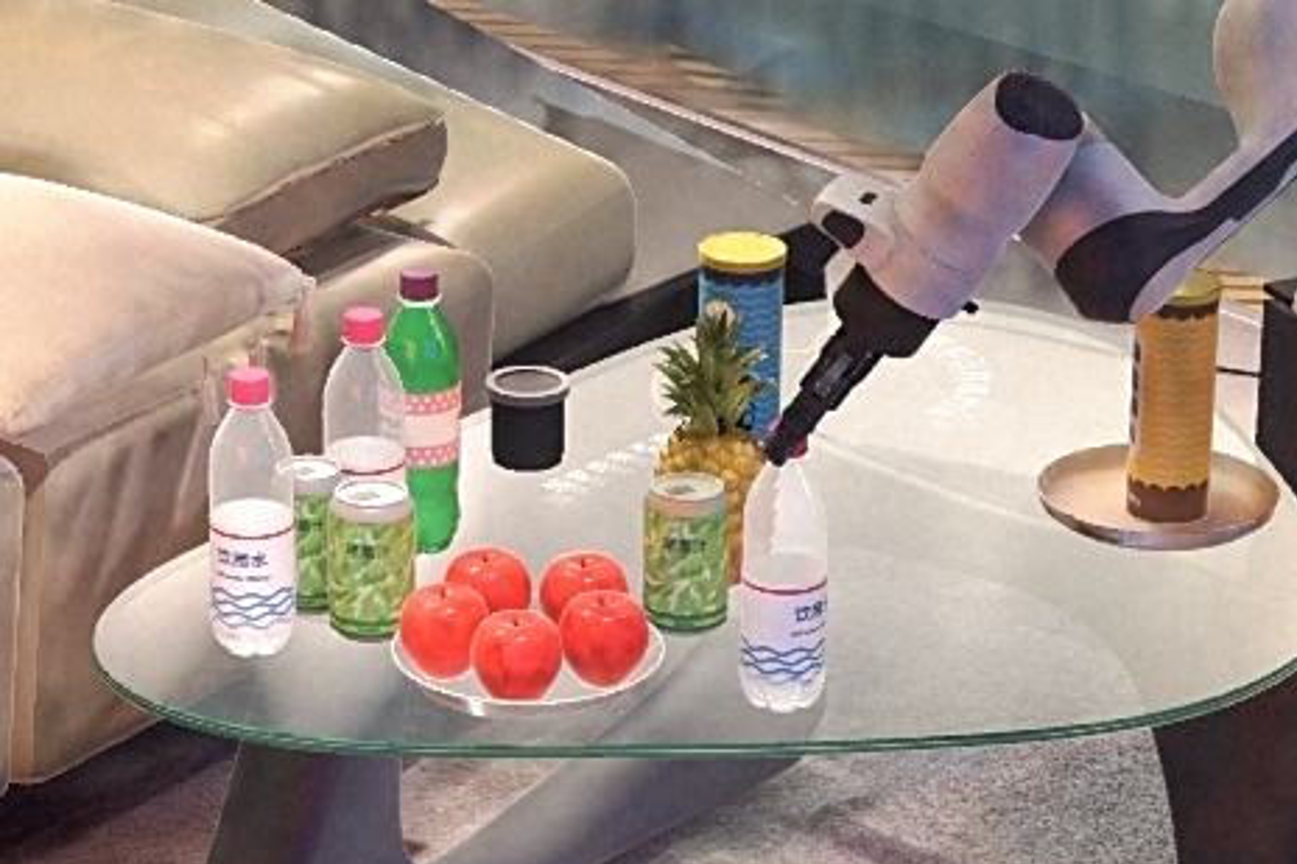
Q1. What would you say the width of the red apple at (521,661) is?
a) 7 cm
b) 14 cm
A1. a

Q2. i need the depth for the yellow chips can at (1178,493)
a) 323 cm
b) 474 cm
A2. b

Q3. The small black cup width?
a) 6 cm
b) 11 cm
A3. a

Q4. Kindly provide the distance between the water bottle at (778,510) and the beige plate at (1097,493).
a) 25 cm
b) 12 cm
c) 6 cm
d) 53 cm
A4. d

